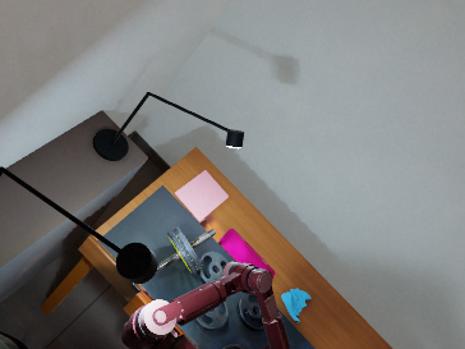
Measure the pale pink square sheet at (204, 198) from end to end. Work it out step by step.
Actual size ≈ 14.7 cm
Endpoints: (190, 181), (213, 209)
Size in pixels = √((213 - 190)² + (209 - 181)²) = 36 px
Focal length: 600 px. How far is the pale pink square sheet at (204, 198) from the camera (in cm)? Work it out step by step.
Distance from the camera = focal length × actual size / size in pixels = 600 × 14.7 / 36 = 245.0 cm
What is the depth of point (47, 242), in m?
2.14
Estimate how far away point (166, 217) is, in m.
2.24
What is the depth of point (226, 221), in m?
2.40
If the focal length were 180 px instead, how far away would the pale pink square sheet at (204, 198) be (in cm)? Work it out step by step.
Distance from the camera = focal length × actual size / size in pixels = 180 × 14.7 / 36 = 73.5 cm
